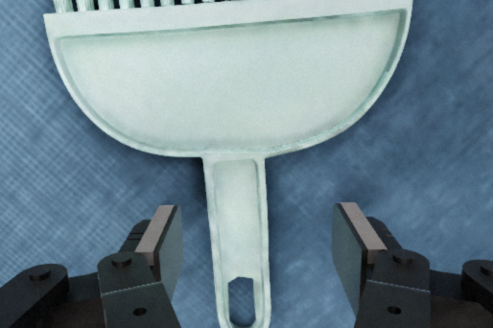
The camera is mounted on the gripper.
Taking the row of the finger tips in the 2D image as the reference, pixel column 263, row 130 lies above it.
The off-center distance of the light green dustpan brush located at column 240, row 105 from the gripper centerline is 0.006 metres left.
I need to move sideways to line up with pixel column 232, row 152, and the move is 0.009 metres left.
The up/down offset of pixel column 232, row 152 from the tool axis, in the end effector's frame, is 0.025 metres up.
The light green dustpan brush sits 0.158 metres from the camera.
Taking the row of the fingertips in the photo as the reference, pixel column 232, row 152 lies above it.
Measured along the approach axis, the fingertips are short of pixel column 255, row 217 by 0.016 metres.
